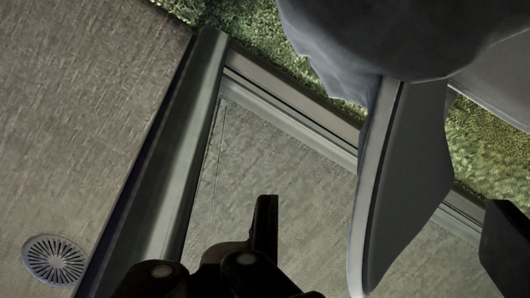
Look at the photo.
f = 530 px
Hey, is the hand aimed at the spot at pixel x=281, y=4 to within about 3 centimetres? (yes/no)
No.
the 3d offset from hand to the spot at pixel x=290, y=27 in hand frame
Round it. Spell it out.
Three centimetres to the left, then six centimetres up, then three centimetres forward.
How far does the arm still need to advance before the fingertips are even with the spot at pixel x=492, y=73? Round it. Spell it out.
Thirty-nine centimetres.
do i go right to grab the spot at pixel x=492, y=73? (yes/no)
Yes.
